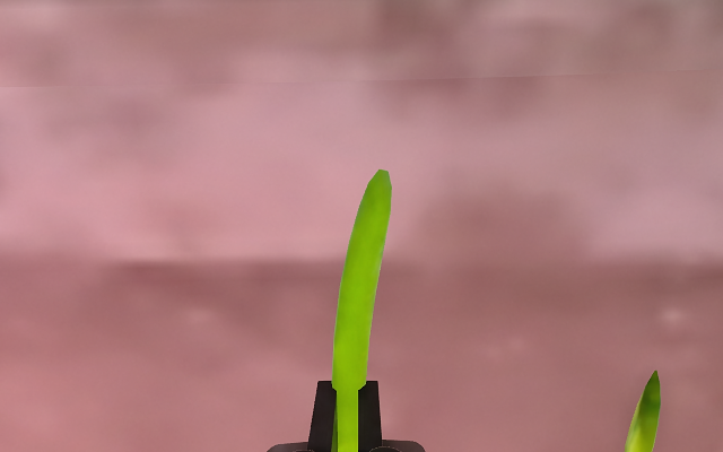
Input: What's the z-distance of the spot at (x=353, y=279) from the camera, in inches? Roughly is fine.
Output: 6 in.
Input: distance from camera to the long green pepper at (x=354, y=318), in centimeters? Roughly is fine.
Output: 16 cm.
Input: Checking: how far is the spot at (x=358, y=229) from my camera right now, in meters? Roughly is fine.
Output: 0.16 m.
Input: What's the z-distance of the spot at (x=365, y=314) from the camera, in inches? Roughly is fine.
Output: 6 in.
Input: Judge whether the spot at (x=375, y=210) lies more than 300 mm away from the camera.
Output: No.
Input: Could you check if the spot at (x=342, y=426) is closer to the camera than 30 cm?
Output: Yes.
